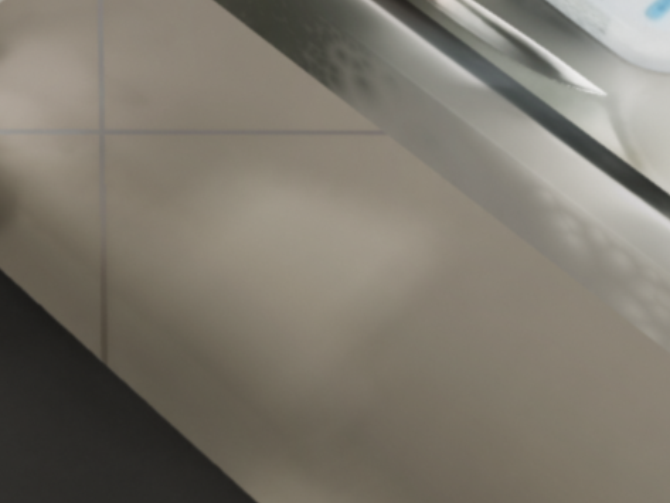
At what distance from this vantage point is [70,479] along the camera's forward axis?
1176 mm

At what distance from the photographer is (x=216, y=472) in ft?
3.911

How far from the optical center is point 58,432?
1.195m

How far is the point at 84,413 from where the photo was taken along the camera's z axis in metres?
1.206
